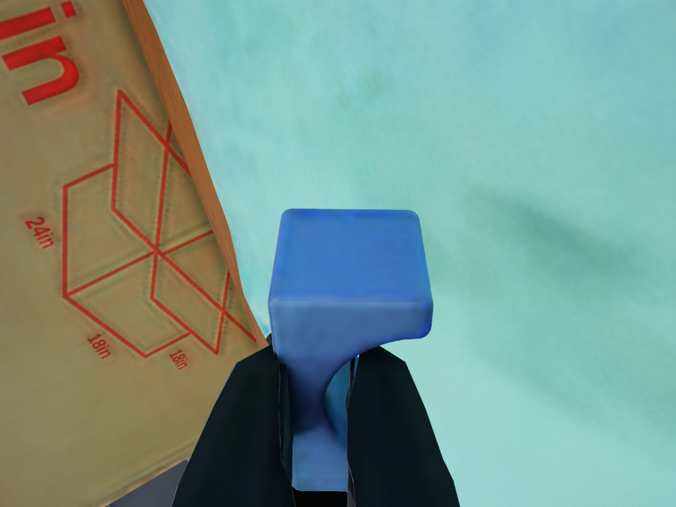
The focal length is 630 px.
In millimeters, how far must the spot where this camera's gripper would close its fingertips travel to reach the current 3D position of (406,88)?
69

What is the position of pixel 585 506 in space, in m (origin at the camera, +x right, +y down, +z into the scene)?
(0.072, 0.074, 0.183)

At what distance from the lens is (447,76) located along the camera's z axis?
0.132 metres

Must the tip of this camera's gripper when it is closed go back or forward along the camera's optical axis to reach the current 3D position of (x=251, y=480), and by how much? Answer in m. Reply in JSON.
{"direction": "back", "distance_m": 0.035}

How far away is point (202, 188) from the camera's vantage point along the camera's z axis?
274mm

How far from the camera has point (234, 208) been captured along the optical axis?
25.3 cm

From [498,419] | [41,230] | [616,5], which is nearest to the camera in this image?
[616,5]

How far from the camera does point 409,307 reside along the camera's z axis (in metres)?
0.109

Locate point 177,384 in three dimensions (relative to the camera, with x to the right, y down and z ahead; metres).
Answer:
(-0.082, 0.067, 0.321)

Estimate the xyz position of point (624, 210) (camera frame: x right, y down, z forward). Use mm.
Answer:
(54, -8, 118)

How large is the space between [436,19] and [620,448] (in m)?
0.113

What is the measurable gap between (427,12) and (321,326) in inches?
2.62

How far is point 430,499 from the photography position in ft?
0.310

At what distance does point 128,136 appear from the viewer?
0.840 ft

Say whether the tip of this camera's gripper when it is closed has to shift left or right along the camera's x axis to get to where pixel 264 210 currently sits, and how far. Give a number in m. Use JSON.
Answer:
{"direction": "left", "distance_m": 0.023}

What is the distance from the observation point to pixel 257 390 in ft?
0.360

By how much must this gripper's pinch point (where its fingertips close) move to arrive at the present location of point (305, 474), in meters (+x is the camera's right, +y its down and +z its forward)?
(-0.003, 0.021, 0.008)

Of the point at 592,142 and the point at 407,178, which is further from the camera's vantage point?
the point at 407,178

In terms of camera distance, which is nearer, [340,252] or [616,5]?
[616,5]

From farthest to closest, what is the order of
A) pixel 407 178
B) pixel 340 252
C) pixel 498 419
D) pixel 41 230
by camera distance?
pixel 41 230 → pixel 498 419 → pixel 407 178 → pixel 340 252

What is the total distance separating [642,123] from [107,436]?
0.285 metres

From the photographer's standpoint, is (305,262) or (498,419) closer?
(305,262)

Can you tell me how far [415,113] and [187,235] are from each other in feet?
0.561

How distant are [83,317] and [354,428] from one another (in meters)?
0.206

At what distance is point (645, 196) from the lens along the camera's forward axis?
0.113 meters

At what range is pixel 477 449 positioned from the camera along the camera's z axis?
0.213 meters

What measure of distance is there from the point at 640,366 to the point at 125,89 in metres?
0.207
